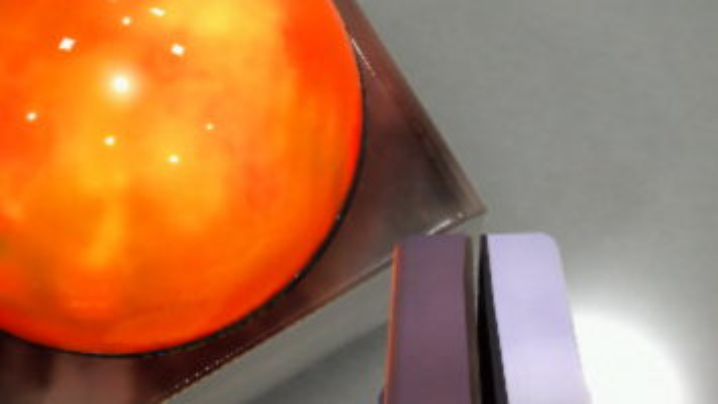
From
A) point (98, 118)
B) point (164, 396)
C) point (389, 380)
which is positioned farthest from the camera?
point (164, 396)

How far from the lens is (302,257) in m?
0.21

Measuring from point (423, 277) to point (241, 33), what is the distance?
0.11 meters

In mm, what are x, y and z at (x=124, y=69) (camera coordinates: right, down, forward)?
(-37, -21, 188)

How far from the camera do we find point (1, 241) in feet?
0.64

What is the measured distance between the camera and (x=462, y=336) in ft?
0.30

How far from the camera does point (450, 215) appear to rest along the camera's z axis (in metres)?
0.22

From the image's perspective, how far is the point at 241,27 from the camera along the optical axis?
198 mm

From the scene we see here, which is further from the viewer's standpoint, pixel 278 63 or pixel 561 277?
pixel 278 63

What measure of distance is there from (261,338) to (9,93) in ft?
0.21

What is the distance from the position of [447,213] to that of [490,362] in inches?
5.32

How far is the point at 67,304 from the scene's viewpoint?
200 mm

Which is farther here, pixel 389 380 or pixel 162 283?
pixel 162 283

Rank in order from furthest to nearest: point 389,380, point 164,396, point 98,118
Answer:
1. point 164,396
2. point 98,118
3. point 389,380

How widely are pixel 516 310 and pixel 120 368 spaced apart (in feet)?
0.46

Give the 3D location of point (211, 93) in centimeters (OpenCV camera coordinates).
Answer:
(-2.4, -1.7, 19.3)

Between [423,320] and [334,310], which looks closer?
[423,320]

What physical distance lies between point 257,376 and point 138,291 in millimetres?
66

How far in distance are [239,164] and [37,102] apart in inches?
1.30

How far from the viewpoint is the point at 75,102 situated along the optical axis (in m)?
0.19

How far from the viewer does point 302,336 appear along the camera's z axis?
241mm

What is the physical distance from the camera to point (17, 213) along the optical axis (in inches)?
7.55

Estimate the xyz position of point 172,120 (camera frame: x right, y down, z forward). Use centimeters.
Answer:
(-2.9, -1.3, 19.0)
